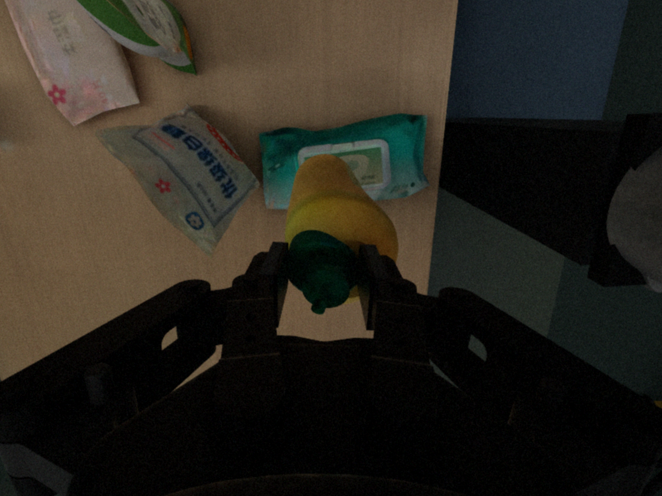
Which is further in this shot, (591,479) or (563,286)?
(563,286)

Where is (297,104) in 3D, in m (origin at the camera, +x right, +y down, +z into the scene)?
(-0.042, -0.182, 0.432)

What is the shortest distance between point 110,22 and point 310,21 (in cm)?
21.8

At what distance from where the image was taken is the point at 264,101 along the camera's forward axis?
0.428m

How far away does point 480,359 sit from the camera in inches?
4.45

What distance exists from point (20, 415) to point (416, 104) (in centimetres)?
46.7

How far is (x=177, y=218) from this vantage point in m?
0.304

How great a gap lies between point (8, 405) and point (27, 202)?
1.750ft

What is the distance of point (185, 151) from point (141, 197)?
0.614 feet

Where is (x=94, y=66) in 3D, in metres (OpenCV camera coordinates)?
(-0.261, -0.201, 0.369)

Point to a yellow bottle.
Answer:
(340, 200)

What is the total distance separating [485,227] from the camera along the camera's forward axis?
129.1 cm

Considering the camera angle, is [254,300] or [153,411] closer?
[153,411]

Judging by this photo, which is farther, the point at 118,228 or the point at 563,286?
the point at 563,286

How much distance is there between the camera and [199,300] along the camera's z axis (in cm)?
10.4

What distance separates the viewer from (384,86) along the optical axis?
0.432 metres

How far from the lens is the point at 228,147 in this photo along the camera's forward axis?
359mm

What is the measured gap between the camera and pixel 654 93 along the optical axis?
3.800 ft
